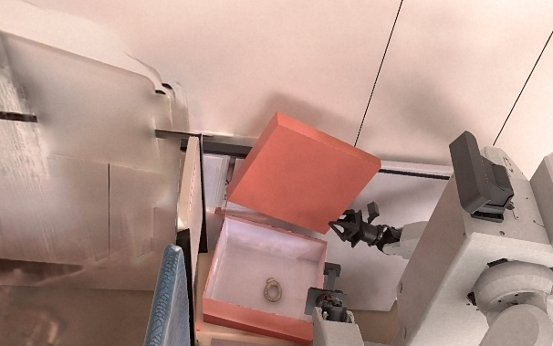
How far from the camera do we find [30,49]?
1.522 metres

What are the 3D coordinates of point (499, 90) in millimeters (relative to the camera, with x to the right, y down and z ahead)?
(641, -236, 1685)

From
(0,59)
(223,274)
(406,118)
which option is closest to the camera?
(0,59)

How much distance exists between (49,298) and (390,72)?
1449 millimetres

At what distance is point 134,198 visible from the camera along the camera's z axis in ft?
6.313

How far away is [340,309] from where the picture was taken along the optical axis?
4.619 ft

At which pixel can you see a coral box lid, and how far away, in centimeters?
(300, 191), 168.0 centimeters

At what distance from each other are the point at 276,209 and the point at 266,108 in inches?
11.46

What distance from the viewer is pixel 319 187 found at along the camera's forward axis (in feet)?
5.483

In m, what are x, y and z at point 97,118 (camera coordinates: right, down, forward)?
(-0.501, -0.155, 1.688)

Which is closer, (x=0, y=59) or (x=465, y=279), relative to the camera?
(x=465, y=279)

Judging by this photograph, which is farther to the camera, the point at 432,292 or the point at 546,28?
the point at 546,28

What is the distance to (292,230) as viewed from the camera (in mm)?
1995

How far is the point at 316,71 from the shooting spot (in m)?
1.609

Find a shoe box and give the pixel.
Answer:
[260,254]

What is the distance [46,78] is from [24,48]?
9.8cm

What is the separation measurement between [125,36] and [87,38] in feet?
0.313

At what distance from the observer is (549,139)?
72.02 inches

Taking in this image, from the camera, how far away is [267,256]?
1.934m
